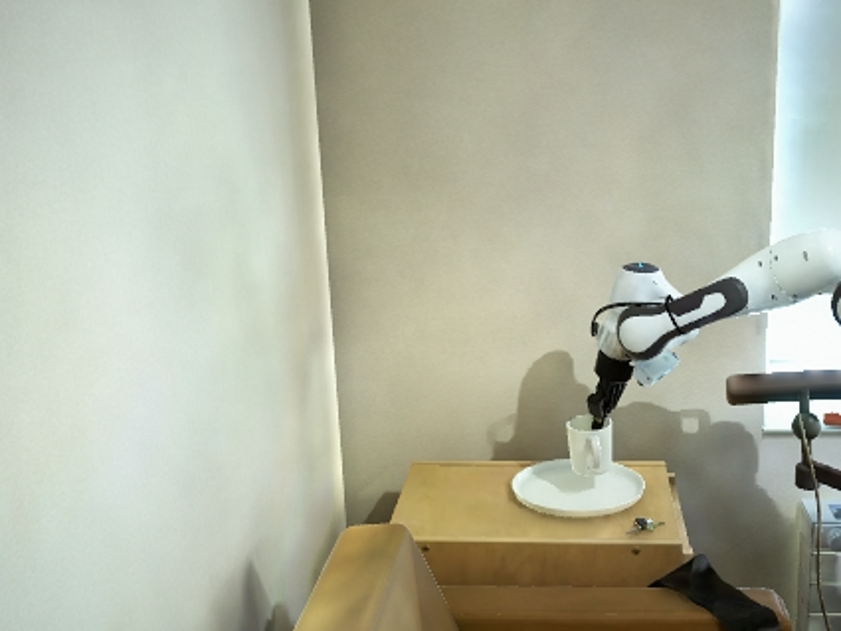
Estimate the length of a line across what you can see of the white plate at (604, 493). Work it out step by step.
Actual size ~ 26.3 cm
Edges: (513, 487), (644, 487)
Size in the image = 644 - 513 = 131 px
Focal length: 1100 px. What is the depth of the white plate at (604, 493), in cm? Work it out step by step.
Distance = focal length * actual size / size in the image = 1100 * 26.3 / 131 = 220.8 cm
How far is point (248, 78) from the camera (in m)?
1.832
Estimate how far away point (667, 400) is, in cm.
241.0
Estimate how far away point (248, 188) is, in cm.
182.7
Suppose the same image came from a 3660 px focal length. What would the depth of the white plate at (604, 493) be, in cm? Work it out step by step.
Distance = focal length * actual size / size in the image = 3660 * 26.3 / 131 = 734.8 cm
